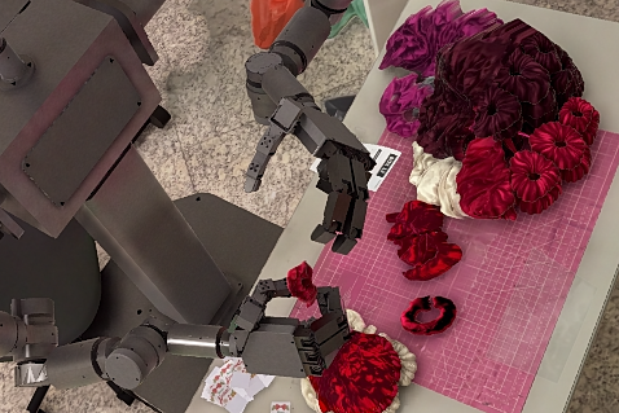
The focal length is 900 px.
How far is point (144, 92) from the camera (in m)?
1.558
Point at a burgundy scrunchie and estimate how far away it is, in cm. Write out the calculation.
Location: (484, 96)
Opposite edges: (484, 138), (500, 88)
Apparent size = √((500 - 484)² + (138 - 88)²) = 52 px
Physical size ≈ 9.9 cm
Depth = focal length · physical size / apparent size = 900 · 9.9 / 52 = 171.3 cm
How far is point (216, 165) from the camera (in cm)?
285.7
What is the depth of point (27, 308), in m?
1.572
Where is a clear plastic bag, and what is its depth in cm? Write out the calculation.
Location: (545, 323)
Opposite edges: (509, 301), (579, 332)
Apparent size = √((579 - 509)² + (332 - 301)²) = 77 px
Physical size ≈ 12.7 cm
Depth = focal length · physical size / apparent size = 900 · 12.7 / 77 = 148.4 cm
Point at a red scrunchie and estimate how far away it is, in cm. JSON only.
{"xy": [303, 290], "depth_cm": 134.7}
